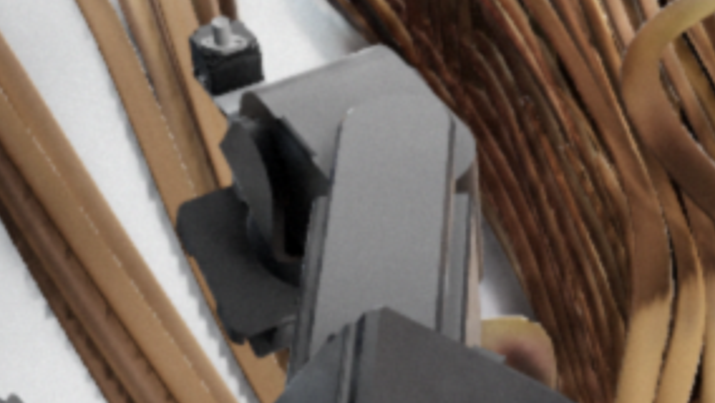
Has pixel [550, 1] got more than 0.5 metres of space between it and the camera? Yes
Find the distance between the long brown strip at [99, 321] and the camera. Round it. Approximately 1.05 metres
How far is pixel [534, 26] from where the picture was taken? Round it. Approximately 1.07 metres
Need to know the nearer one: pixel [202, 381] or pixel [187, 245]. Pixel [187, 245]
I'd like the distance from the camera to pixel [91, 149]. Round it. Approximately 1.12 metres
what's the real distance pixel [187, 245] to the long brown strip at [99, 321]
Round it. Approximately 0.17 metres
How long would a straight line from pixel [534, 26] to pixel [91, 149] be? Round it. Approximately 0.24 metres
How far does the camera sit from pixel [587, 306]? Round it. Approximately 1.01 metres
